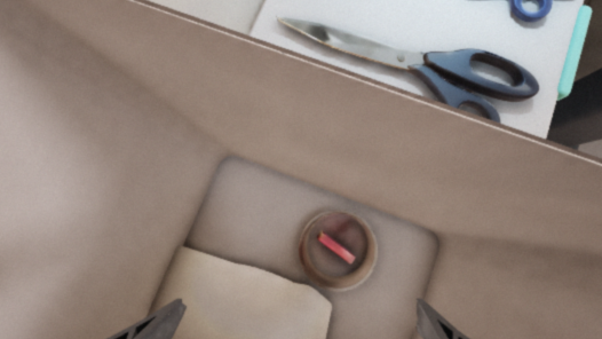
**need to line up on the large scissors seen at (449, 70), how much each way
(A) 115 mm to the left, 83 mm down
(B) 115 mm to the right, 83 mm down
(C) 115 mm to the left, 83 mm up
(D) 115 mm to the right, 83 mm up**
D

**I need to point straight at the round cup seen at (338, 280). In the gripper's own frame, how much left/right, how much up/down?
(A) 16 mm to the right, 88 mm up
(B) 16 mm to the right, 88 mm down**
B

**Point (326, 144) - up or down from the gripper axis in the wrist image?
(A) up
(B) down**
A

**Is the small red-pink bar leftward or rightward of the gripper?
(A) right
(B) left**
A

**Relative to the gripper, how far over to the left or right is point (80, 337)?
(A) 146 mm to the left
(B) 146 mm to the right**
A

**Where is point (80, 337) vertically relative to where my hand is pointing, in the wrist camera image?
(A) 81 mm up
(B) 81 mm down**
B

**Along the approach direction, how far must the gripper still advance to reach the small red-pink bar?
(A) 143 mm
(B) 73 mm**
A

